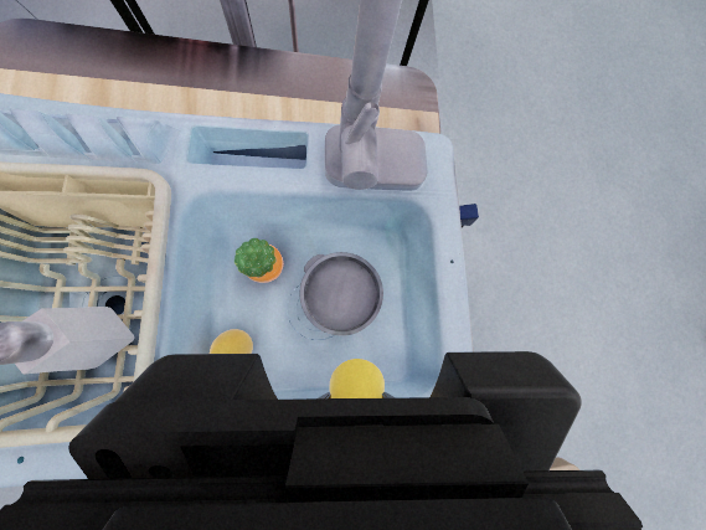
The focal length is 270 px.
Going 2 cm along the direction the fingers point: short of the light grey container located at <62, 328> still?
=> Yes.
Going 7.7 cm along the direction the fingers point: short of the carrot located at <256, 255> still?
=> Yes.
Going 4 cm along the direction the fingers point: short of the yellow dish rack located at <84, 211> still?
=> Yes.
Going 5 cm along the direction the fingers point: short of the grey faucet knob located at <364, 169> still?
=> Yes.
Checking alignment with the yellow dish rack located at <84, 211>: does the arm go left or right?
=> Left!
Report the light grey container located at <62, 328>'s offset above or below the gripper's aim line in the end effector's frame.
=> Shift 2.4 cm up.
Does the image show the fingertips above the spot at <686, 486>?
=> Yes.
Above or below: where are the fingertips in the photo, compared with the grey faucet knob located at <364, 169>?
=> The fingertips appear below the grey faucet knob located at <364, 169> in the photo.
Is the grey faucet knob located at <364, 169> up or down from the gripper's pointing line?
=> You'd move up.
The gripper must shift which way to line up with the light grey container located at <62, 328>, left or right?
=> The answer is left.
